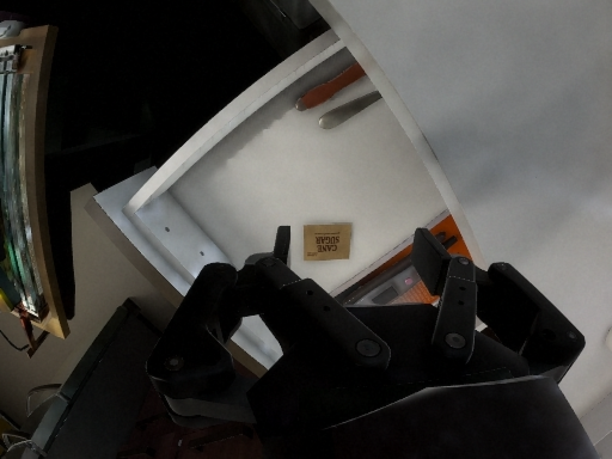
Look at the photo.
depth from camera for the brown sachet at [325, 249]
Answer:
382 millimeters.
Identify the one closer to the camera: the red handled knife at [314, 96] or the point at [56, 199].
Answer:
The red handled knife at [314, 96].
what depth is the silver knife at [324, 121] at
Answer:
322 millimeters.
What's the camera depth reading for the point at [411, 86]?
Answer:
174 millimeters.
